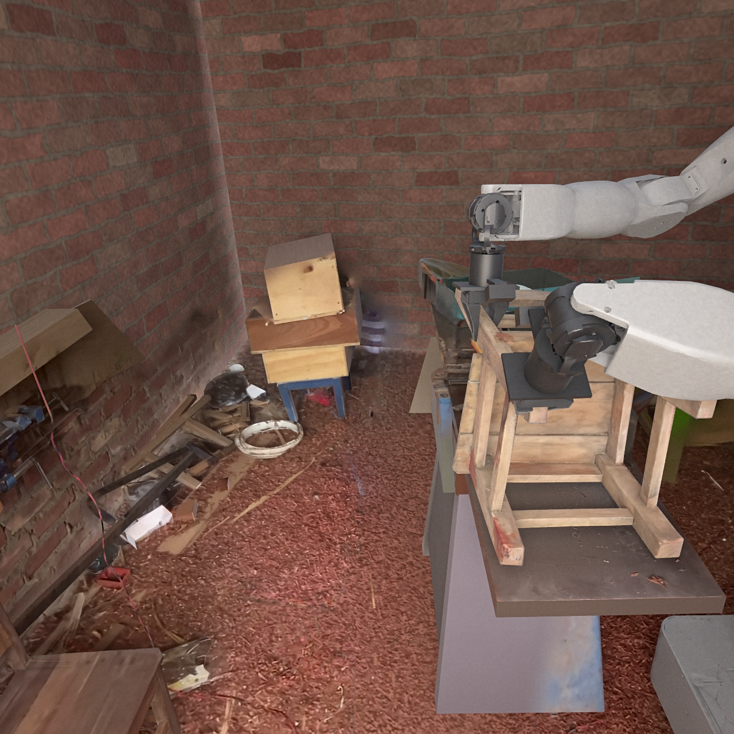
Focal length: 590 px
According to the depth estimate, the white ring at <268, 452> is 8.6 feet from the camera.
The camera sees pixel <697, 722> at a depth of 4.3 feet.
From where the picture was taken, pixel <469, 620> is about 4.8 feet away.
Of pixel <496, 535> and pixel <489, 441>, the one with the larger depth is pixel <489, 441>.
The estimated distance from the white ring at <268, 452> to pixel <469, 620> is 4.5 feet.
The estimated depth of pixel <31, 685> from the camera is 4.5 feet.
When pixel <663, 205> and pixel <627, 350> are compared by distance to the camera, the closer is pixel <627, 350>.
